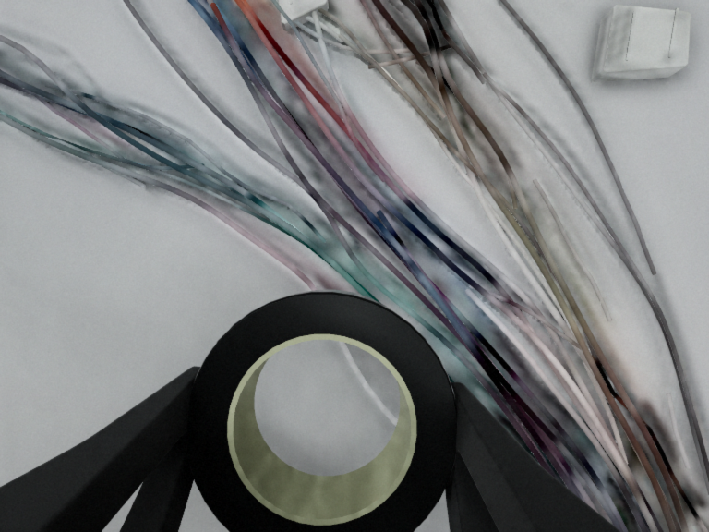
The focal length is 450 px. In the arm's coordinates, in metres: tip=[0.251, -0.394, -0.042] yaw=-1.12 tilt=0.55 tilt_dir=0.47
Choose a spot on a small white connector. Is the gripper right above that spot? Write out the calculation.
Small white connector: pixel (641, 49)
Spot straight below the gripper: (335, 359)
Error right in the picture ≈ 0.093 m
Error up in the picture ≈ 0.106 m
Picture right, in the arm's axes = (cos(yaw), sin(yaw)) = (cos(-1.12), sin(-1.12)) = (0.436, -0.900)
Picture up, in the arm's axes = (-sin(yaw), cos(yaw)) = (0.900, 0.436)
Move = error right * picture right + error up * picture up = 0.093 * (0.436, -0.900) + 0.106 * (0.900, 0.436) = (0.136, -0.037) m
Target = tip + move = (0.251, -0.394) + (0.136, -0.037) = (0.387, -0.431) m
Length of the move = sqrt(0.136^2 + (-0.037)^2) = 0.141 m
Lined up (within 0.02 m)? 0.141 >= 0.02, so no
